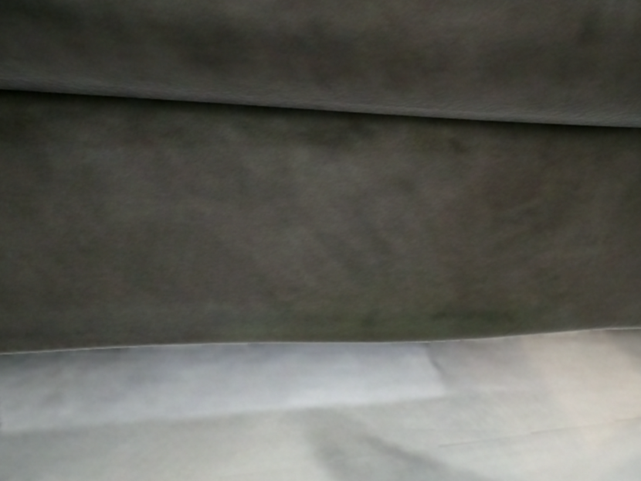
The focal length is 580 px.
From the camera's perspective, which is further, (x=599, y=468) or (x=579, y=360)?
(x=579, y=360)

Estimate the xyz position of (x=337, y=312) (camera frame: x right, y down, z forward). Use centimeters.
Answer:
(1.0, 3.9, 31.1)

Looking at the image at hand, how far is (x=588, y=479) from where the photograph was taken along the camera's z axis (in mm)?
344

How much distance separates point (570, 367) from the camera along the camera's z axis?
1.392 ft

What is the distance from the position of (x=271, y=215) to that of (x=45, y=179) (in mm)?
92

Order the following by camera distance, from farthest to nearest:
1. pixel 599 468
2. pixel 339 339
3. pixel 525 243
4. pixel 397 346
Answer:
pixel 397 346
pixel 599 468
pixel 339 339
pixel 525 243

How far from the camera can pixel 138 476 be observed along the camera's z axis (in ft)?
1.028

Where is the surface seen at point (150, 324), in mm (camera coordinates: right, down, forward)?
(-86, 43, 296)

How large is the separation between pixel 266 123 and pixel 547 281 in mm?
189

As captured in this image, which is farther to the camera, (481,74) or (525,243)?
(525,243)

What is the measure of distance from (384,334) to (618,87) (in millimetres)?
174

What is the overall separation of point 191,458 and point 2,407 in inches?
4.58

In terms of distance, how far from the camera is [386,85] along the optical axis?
0.703 ft

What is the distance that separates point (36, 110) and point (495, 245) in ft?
0.712

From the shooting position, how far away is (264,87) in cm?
21.5

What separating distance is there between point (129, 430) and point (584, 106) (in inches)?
11.58

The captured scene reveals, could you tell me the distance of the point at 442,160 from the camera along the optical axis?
0.843 feet

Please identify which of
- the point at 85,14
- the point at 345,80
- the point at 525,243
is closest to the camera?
the point at 85,14

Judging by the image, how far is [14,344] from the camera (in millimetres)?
288

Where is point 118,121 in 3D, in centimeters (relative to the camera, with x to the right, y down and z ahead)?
(-7.7, -4.5, 22.4)

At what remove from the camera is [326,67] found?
0.665 feet

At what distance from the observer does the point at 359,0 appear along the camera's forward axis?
0.183m

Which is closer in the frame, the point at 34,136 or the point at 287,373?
the point at 34,136
